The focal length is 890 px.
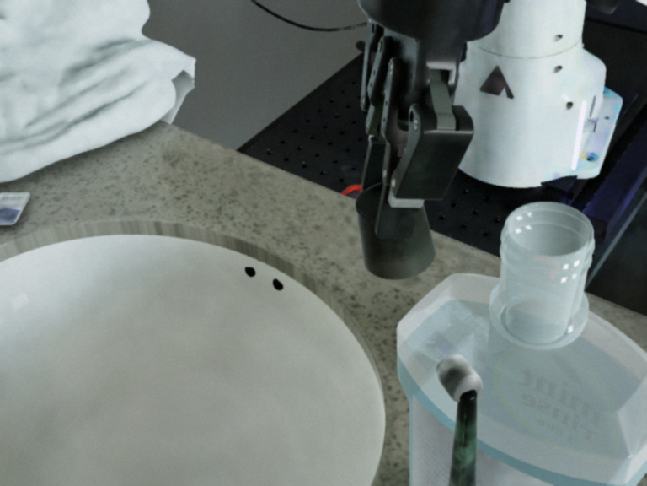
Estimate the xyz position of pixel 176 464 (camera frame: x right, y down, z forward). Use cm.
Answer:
(-12.7, 19.2, 76.8)

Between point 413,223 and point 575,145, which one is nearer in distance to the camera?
point 413,223

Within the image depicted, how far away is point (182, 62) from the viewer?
96.9 cm

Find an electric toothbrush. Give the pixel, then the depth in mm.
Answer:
[462,457], 327 mm

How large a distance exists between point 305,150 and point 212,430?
0.38 metres

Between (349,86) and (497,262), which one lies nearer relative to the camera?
(497,262)

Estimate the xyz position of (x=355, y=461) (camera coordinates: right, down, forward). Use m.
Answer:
(0.024, 0.169, 0.687)

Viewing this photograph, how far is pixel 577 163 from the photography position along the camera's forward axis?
0.92 meters

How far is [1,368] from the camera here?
0.81m

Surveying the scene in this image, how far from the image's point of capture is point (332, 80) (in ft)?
3.84

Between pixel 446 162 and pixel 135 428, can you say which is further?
pixel 135 428

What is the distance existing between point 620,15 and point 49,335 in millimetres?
871

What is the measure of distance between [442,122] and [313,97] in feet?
2.33

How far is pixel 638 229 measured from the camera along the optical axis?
91.4 cm

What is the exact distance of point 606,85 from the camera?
3.390 ft

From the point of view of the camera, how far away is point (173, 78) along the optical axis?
1.01m

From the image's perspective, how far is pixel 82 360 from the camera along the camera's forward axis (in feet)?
2.71

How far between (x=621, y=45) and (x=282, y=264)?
598mm
